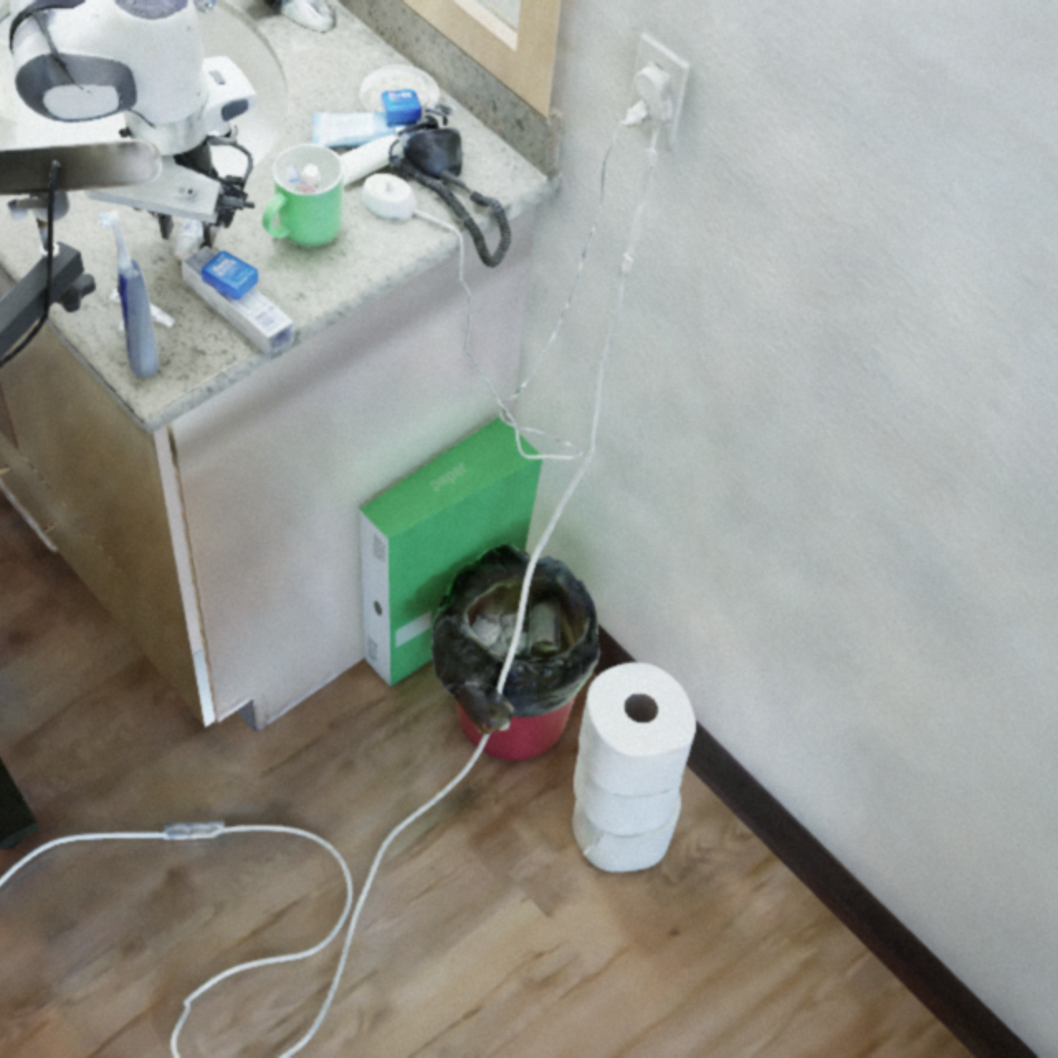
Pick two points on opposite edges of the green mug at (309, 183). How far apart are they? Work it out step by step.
Real span ~ 10.8 cm
Edges: (297, 244), (318, 145)
Span in pixels = sqrt((318 - 297)**2 + (244 - 145)**2) = 101 px
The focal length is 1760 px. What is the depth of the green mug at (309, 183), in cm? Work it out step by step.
Distance = focal length * real span / span in pixels = 1760 * 10.8 / 101 = 188.2 cm
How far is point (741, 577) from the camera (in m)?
2.160
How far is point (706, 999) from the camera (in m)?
2.338
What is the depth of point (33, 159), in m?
1.132
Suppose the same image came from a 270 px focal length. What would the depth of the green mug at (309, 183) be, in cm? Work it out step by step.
Distance = focal length * real span / span in pixels = 270 * 10.8 / 101 = 28.9 cm
